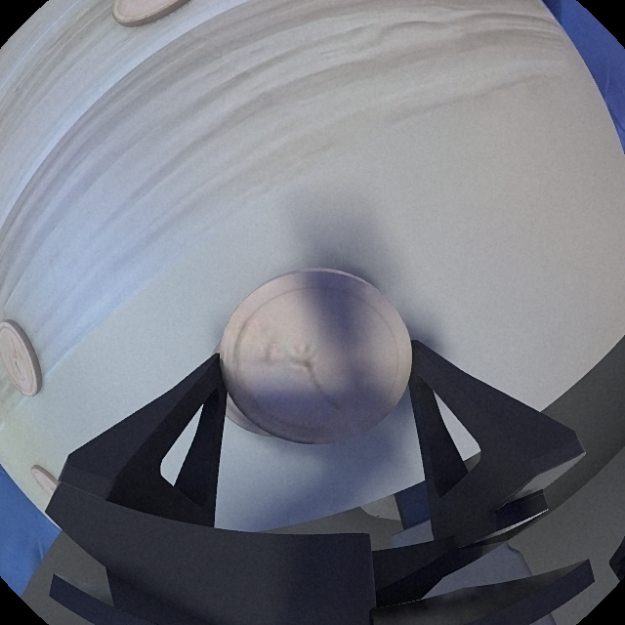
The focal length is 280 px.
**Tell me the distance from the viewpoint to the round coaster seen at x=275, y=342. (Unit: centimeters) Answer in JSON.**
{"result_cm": 10.7}

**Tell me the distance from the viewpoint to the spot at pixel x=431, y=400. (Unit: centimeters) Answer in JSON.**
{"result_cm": 9.8}

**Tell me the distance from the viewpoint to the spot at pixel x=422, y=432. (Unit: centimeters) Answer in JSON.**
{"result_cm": 9.6}

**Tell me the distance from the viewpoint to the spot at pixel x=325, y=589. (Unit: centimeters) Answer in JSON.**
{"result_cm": 2.8}

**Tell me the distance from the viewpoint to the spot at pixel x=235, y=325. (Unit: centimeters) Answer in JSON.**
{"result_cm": 10.5}

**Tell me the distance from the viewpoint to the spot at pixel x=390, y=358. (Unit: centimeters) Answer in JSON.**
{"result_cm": 10.9}

